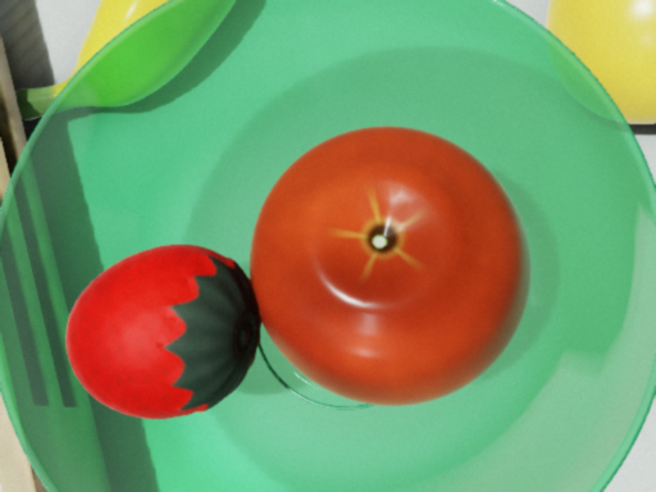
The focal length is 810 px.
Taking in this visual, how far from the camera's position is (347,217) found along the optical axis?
0.19m

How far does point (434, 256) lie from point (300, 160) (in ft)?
0.14

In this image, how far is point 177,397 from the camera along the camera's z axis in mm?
188

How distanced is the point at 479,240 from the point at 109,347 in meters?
0.09

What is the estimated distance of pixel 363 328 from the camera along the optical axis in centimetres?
18.4

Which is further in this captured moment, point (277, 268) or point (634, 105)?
point (634, 105)

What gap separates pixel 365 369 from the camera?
186 mm

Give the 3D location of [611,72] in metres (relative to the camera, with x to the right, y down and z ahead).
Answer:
(0.079, -0.048, 0.226)

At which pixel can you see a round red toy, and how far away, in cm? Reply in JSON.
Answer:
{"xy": [360, 235], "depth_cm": 18.9}

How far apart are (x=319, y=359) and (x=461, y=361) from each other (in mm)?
33

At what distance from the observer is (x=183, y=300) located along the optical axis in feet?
0.61

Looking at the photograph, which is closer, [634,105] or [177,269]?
[177,269]

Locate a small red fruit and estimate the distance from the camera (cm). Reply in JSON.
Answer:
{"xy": [140, 332], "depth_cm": 18.2}

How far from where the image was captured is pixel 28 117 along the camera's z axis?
0.27 metres

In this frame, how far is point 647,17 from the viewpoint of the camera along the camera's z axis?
0.21 metres

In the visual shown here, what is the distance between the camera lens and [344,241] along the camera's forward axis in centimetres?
18.8

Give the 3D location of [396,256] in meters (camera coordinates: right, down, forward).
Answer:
(0.016, 0.002, 0.187)

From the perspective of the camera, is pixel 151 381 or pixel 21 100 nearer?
pixel 151 381

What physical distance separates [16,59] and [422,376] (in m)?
0.19
